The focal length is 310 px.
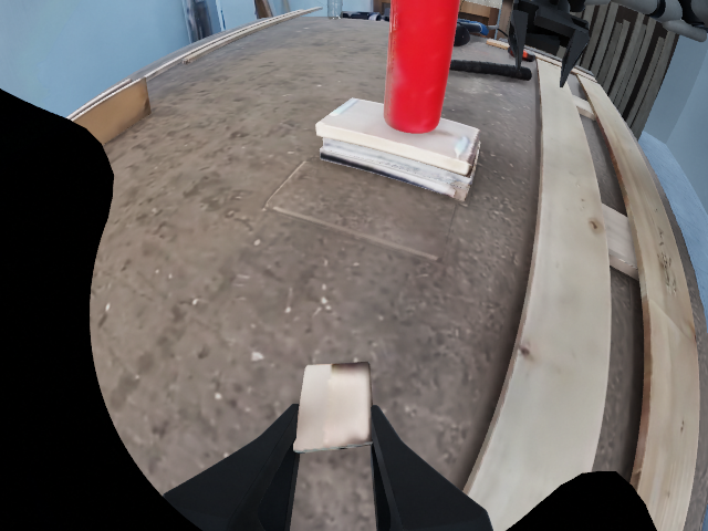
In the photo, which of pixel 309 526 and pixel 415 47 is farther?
pixel 415 47

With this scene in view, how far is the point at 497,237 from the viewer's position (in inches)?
9.99

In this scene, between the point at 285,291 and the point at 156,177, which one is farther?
the point at 156,177

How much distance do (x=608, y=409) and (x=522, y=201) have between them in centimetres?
21.5

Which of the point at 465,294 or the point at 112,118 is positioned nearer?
the point at 465,294

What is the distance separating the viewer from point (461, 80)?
19.63 inches

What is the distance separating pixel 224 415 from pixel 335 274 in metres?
0.128

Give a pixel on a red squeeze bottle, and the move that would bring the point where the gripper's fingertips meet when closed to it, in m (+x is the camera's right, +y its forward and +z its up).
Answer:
[423, 70], offset (0.065, 0.093, 0.224)

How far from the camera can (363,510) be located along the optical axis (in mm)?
136

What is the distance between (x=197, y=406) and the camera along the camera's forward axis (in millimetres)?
170

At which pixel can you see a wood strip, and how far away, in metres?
(245, 33), 0.785 metres

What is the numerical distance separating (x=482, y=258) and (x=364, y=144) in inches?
5.91

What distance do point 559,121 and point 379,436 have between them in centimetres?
49.3

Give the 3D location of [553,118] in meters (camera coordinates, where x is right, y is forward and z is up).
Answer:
(0.304, 0.366, 0.223)

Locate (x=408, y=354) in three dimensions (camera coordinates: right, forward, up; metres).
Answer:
(0.036, 0.194, -0.058)

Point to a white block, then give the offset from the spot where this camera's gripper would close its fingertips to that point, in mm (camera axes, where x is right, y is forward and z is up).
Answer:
(324, 396), offset (-4, -2, 10)

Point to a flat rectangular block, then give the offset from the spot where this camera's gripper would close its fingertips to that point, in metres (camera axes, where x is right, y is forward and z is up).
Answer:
(325, 156), offset (-0.022, 0.190, 0.179)

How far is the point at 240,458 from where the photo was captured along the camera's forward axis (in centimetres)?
7.2

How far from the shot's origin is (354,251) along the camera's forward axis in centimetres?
24.5

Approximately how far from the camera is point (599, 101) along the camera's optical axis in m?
0.469

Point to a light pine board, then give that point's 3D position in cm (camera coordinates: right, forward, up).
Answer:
(660, 398), at (22.4, 13.1, -9.7)

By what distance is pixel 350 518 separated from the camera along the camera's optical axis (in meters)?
0.133
